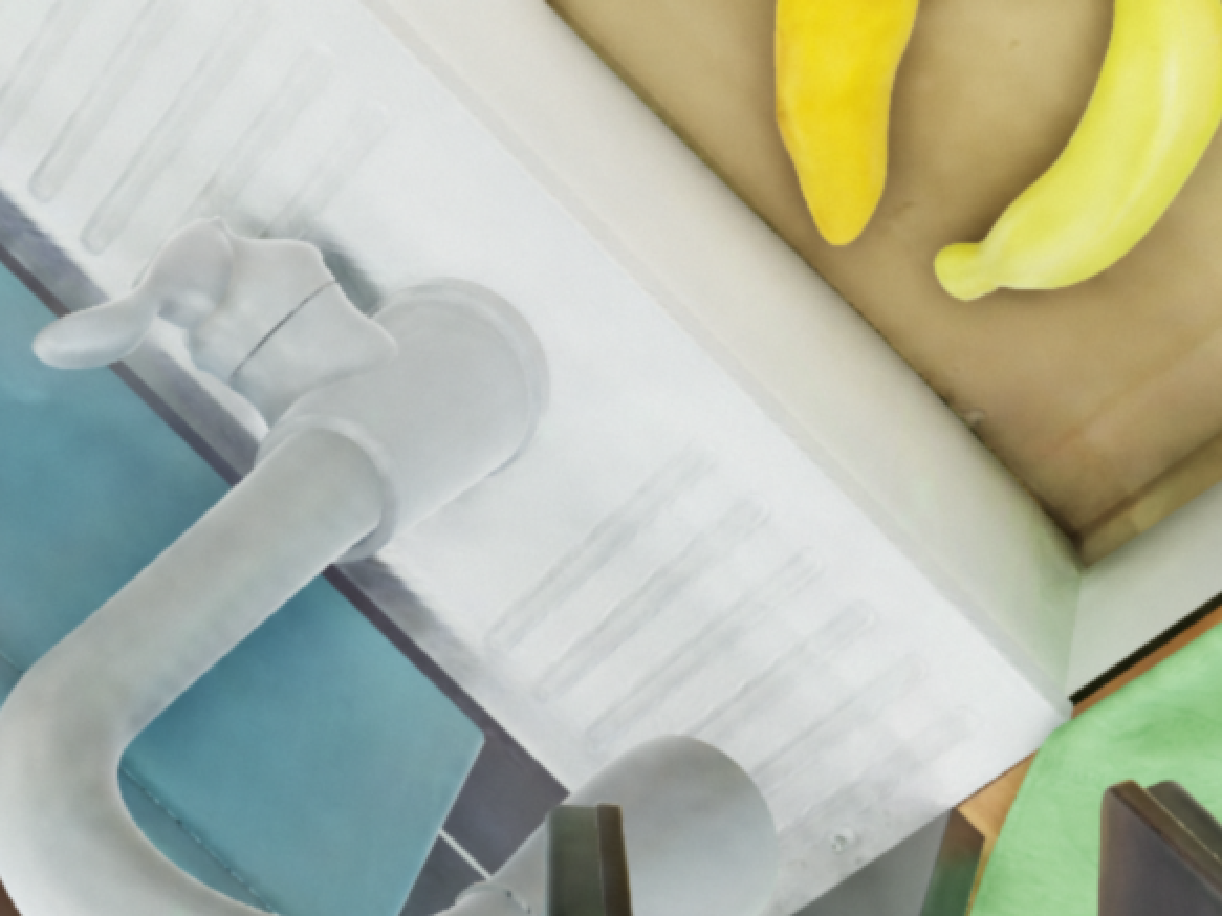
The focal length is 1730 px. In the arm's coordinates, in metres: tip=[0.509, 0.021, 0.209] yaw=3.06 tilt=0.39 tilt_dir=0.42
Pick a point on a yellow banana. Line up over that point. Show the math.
Yellow banana: pixel (1179, 51)
Going straight down, the gripper lands at: (1059, 179)
Error right in the image ≈ 0.024 m
Error up in the image ≈ 0.031 m
Image right, in the arm's axes = (cos(yaw), sin(yaw)) = (cos(3.06), sin(3.06)) = (-0.997, 0.082)
Image up, in the arm's axes = (-sin(yaw), cos(yaw)) = (-0.082, -0.997)
Move = error right × image right + error up × image up = 0.024 × (-0.997, 0.082) + 0.031 × (-0.082, -0.997) = (-0.026, -0.029) m
Target = tip + move = (0.509, 0.021) + (-0.026, -0.029) = (0.483, -0.008) m
Length of the move = √((-0.026)² + (-0.029)²) = 0.039 m
Already lined up (within 0.02 m)? 0.039 ≥ 0.02, so no
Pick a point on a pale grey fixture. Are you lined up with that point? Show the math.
Pale grey fixture: pixel (204, 265)
Going straight down, the gripper lands at: (1059, 179)
Error right in the image ≈ -0.167 m
Error up in the image ≈ 0.004 m
Image right, in the arm's axes = (cos(yaw), sin(yaw)) = (cos(3.06), sin(3.06)) = (-0.997, 0.082)
Image up, in the arm's axes = (-sin(yaw), cos(yaw)) = (-0.082, -0.997)
Move = error right × image right + error up × image up = -0.167 × (-0.997, 0.082) + 0.004 × (-0.082, -0.997) = (0.166, -0.018) m
Target = tip + move = (0.509, 0.021) + (0.166, -0.018) = (0.675, 0.003) m
Length of the move = √(0.166² + (-0.018)²) = 0.167 m
Lined up (within 0.02 m)? 0.167 ≥ 0.02, so no
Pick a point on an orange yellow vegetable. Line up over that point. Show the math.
Orange yellow vegetable: pixel (812, 78)
Going straight down, the gripper lands at: (1059, 179)
Error right in the image ≈ -0.062 m
Error up in the image ≈ 0.023 m
Image right, in the arm's axes = (cos(yaw), sin(yaw)) = (cos(3.06), sin(3.06)) = (-0.997, 0.082)
Image up, in the arm's axes = (-sin(yaw), cos(yaw)) = (-0.082, -0.997)
Move = error right × image right + error up × image up = -0.062 × (-0.997, 0.082) + 0.023 × (-0.082, -0.997) = (0.060, -0.028) m
Target = tip + move = (0.509, 0.021) + (0.060, -0.028) = (0.569, -0.007) m
Length of the move = √(0.060² + (-0.028)²) = 0.066 m
Already lined up (within 0.02 m)? 0.066 ≥ 0.02, so no
